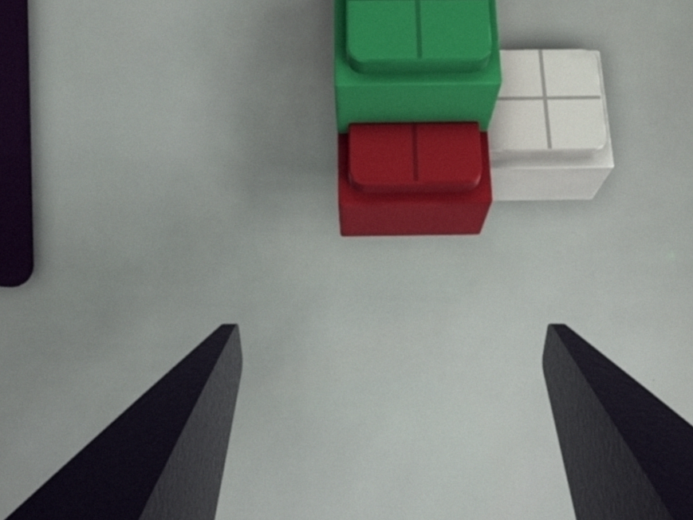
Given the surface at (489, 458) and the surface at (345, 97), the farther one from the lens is the surface at (489, 458).
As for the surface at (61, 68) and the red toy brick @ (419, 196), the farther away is the surface at (61, 68).
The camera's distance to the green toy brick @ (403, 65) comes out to 147 millimetres.
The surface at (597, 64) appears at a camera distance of 193 millimetres.
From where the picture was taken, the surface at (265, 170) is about 227 millimetres away.
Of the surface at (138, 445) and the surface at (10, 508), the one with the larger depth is the surface at (10, 508).
